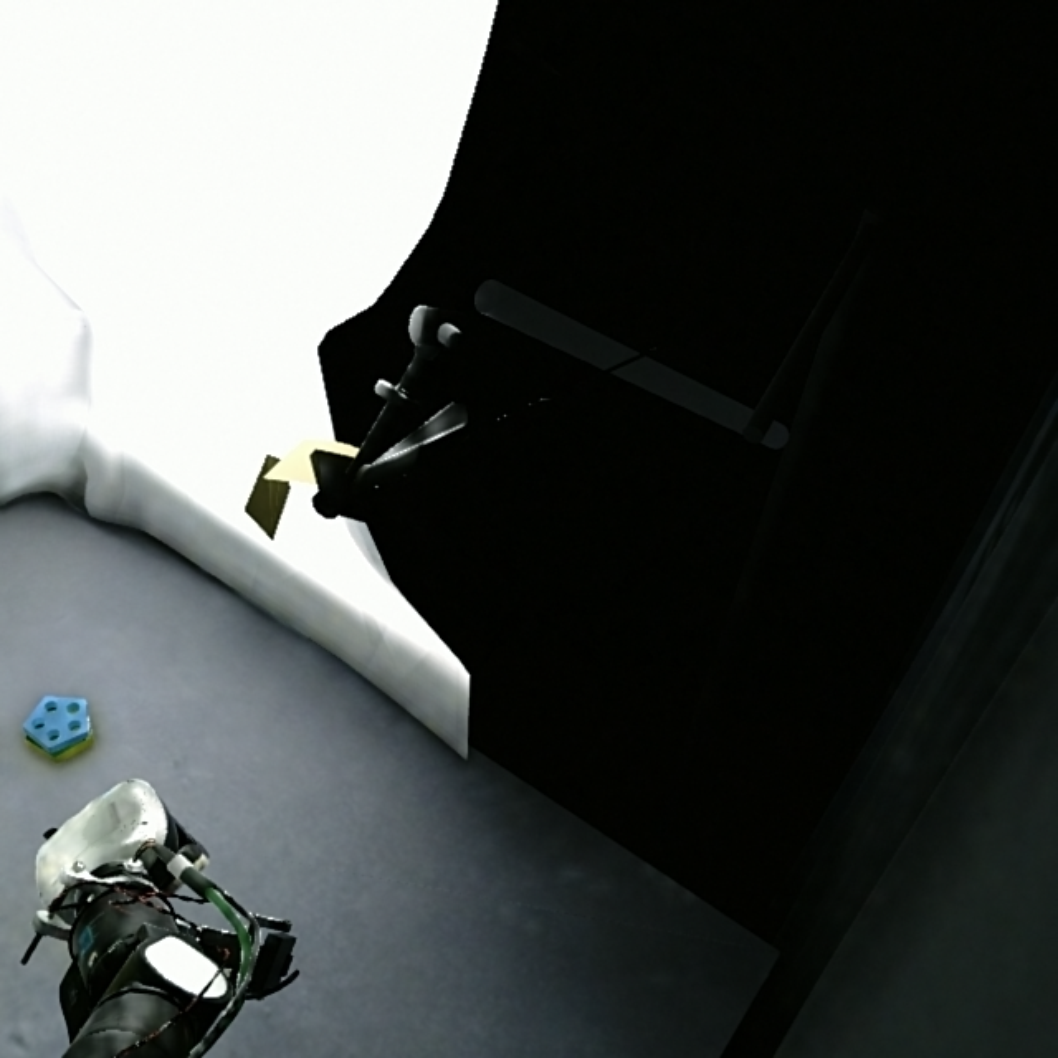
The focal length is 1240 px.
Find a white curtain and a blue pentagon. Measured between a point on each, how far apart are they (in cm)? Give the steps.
White curtain: at (346, 600), depth: about 104.7 cm
Blue pentagon: at (40, 714), depth: about 103.6 cm
Difference in the image plane: about 27.1 cm
Depth difference = 104.7 - 103.6 = 1.1 cm
Distance = sqrt(difference in the image plane^2 + depth difference^2) = sqrt(27.1^2 + 1.1^2) = 27.1 cm
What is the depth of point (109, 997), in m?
0.623
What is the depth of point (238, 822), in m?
1.012
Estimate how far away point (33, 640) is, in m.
1.115
